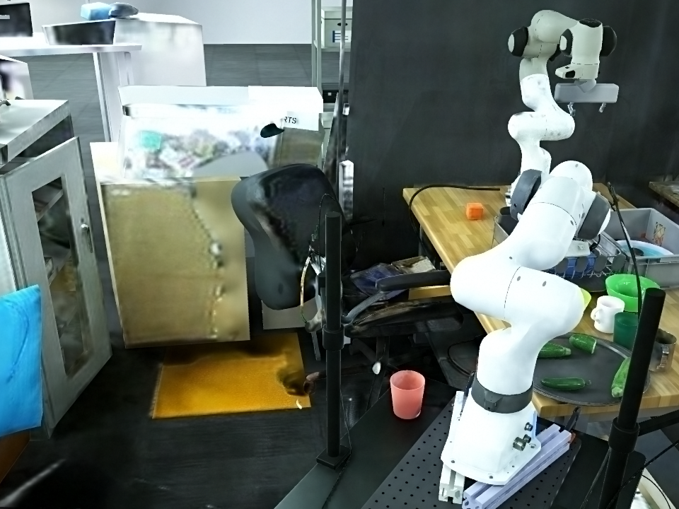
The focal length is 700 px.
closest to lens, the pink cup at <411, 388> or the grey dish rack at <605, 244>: the pink cup
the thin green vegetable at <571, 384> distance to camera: 1.68 meters
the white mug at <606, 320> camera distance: 1.93 meters
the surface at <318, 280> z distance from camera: 1.52 meters
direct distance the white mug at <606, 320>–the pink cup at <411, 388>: 0.66 meters
